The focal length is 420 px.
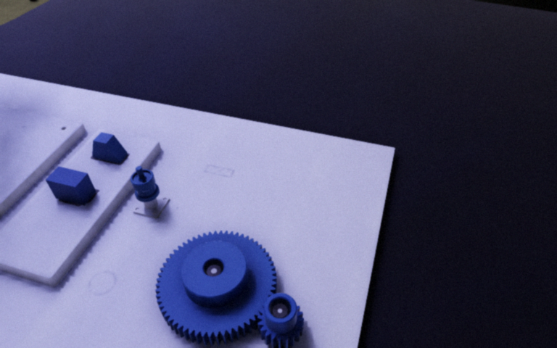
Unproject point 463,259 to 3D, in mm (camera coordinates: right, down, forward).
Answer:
(107, 49, 245)

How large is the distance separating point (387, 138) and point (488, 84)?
0.409 ft

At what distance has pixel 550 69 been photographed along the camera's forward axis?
38.8 cm

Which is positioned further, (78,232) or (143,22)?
(143,22)

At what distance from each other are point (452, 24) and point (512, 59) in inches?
3.20

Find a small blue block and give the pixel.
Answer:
(105,145)

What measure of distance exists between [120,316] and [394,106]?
0.840 feet

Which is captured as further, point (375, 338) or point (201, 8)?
point (201, 8)

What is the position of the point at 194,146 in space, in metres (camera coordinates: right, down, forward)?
(-0.062, -0.020, 0.310)

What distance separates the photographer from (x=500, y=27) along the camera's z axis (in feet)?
1.469

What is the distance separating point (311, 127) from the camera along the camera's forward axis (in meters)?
0.334

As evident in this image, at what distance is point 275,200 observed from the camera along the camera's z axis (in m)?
0.271

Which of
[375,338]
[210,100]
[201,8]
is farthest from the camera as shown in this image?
[201,8]

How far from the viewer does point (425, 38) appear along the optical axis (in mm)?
434

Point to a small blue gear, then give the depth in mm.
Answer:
[294, 322], 198 mm

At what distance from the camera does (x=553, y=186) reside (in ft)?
0.935

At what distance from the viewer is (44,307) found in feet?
0.725

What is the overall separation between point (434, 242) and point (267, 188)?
0.108 meters

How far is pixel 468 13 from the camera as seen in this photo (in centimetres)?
47.3

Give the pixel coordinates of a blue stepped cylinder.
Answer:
[147, 184]
